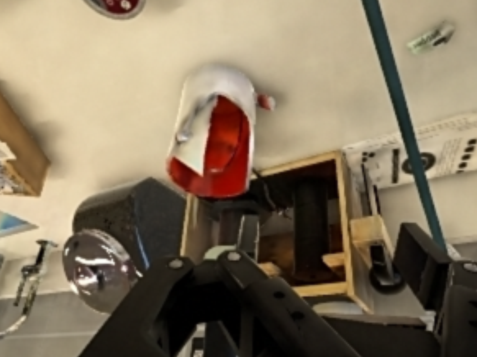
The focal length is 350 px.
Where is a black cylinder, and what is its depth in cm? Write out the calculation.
Location: (313, 190)
Endpoints: (313, 178), (313, 281)
Size in pixels = 281 - 178 = 103 px
Real size ≈ 15.0 cm
Depth = focal length · real size / size in pixels = 350 · 15.0 / 103 = 51.0 cm
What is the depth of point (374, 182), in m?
0.53
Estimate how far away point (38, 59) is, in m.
0.35
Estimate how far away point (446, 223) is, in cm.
48.7
